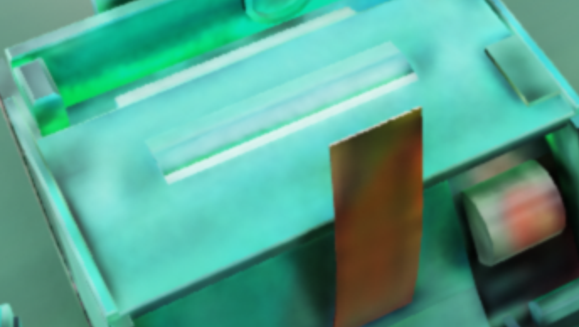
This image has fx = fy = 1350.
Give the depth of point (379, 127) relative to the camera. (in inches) Depth: 6.4 inches.
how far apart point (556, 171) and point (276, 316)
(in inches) ~1.8 inches
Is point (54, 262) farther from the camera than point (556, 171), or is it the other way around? Probably point (54, 262).
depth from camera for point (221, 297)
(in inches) It's about 7.2 inches away.
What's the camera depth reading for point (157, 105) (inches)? Somewhere near 7.6 inches.
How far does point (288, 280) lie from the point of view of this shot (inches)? Close to 7.3 inches.
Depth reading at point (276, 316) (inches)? Around 7.3 inches.
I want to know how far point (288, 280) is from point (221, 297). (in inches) About 0.4 inches.
